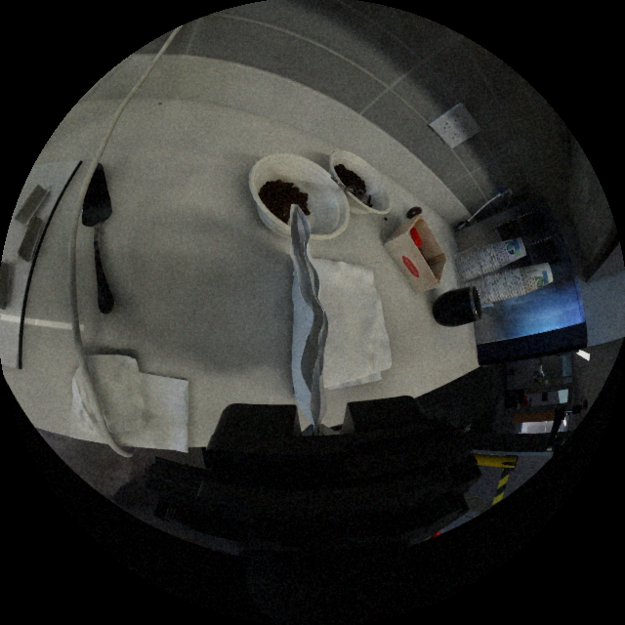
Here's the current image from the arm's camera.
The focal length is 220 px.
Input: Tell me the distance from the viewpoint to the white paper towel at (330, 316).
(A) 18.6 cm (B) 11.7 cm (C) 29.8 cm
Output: (C) 29.8 cm
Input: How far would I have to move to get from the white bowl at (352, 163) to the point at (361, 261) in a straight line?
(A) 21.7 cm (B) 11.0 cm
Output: (A) 21.7 cm
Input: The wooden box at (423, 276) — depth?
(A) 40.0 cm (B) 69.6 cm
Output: (A) 40.0 cm
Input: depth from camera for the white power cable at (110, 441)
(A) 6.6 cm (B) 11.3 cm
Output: (B) 11.3 cm
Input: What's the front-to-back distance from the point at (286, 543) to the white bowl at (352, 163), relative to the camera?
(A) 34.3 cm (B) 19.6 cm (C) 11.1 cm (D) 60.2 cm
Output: (A) 34.3 cm
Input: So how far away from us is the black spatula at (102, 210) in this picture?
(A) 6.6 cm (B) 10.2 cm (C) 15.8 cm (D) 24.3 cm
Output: (C) 15.8 cm
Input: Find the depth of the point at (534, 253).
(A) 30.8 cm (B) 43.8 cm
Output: (B) 43.8 cm
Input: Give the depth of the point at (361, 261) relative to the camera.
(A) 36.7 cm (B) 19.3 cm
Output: (A) 36.7 cm
